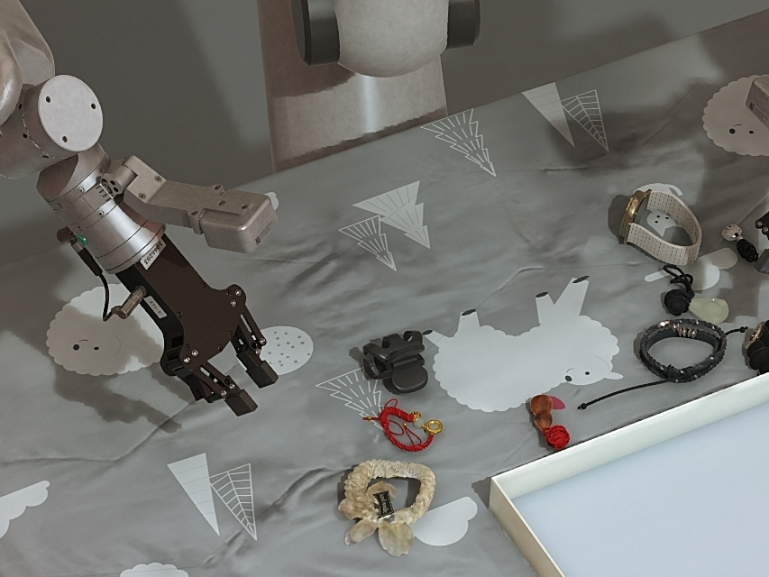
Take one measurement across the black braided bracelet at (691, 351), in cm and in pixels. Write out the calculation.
Real size ≈ 6.8 cm
Edge pixels: (640, 345), (722, 356)
Size in the image = √((722 - 640)² + (356 - 345)²) = 83 px
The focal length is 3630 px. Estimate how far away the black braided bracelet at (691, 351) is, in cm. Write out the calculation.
Distance from the camera = focal length × real size / size in the image = 3630 × 6.8 / 83 = 297.4 cm
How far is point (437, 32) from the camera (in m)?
3.096
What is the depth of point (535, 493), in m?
2.852
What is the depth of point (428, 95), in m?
3.406
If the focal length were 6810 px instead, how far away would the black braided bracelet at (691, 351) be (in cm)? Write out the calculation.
Distance from the camera = focal length × real size / size in the image = 6810 × 6.8 / 83 = 557.9 cm
